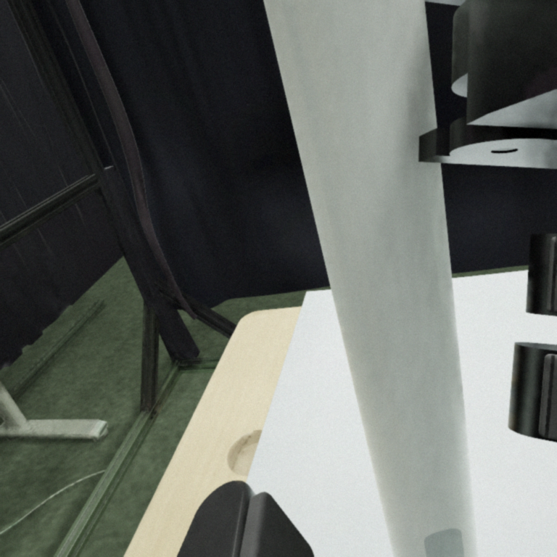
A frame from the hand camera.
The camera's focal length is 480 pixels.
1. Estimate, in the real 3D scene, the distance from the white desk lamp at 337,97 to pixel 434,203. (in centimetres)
2.2 centimetres.
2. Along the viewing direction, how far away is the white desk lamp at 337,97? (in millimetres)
62 millimetres.
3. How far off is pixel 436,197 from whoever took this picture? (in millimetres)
72 millimetres.
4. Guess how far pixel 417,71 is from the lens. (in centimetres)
6.3 centimetres.
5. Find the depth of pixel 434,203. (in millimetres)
72 millimetres.
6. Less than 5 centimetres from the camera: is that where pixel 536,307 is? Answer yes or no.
No.
